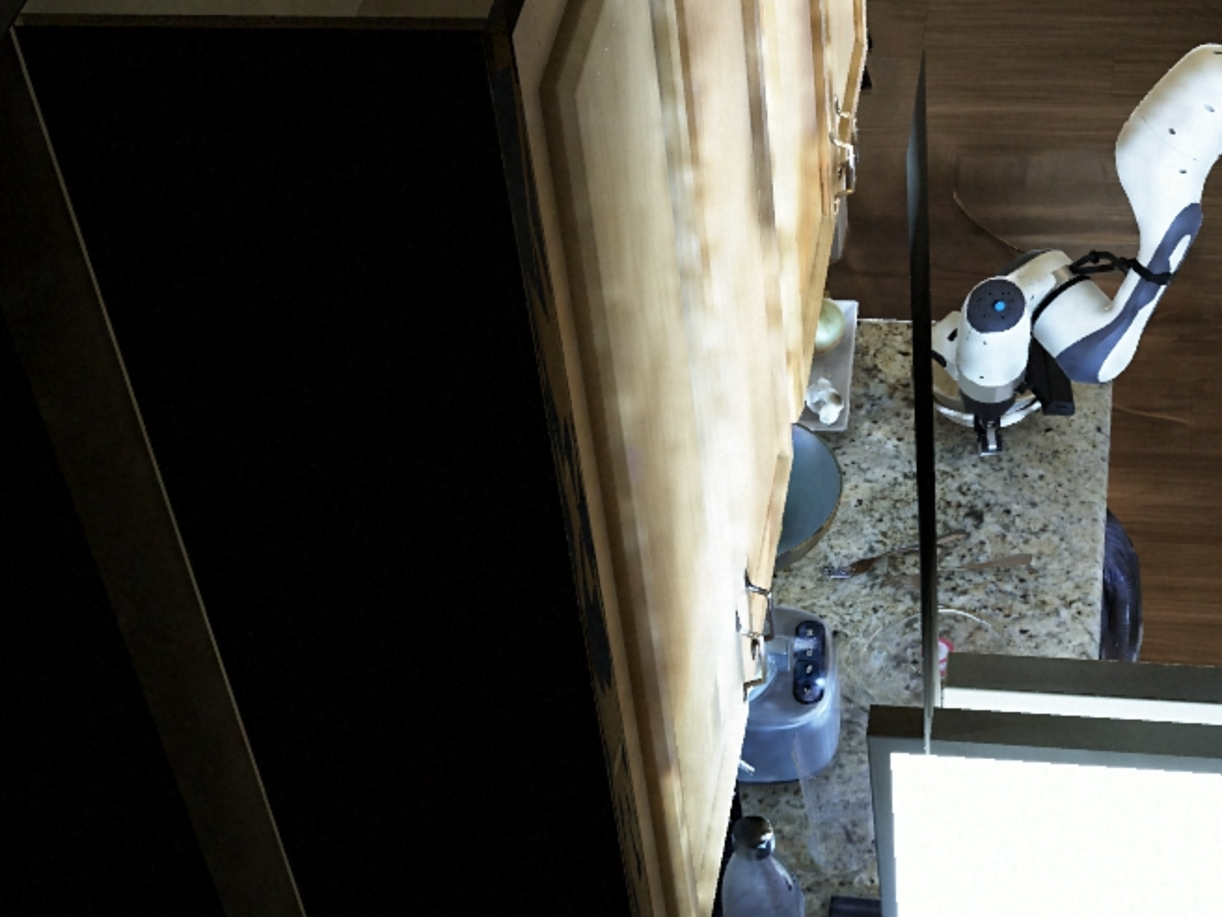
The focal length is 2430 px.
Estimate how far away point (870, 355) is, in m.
3.475
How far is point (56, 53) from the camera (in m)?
1.472
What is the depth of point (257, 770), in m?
1.958
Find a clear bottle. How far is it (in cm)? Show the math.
Location: (766, 895)
Opposite edges: (723, 916), (799, 909)
Size in the image = sqrt((799 - 723)**2 + (916 - 909)**2) = 76 px
True size ~ 8.2 cm
Depth = focal length * true size / size in the image = 2430 * 8.2 / 76 = 262.2 cm
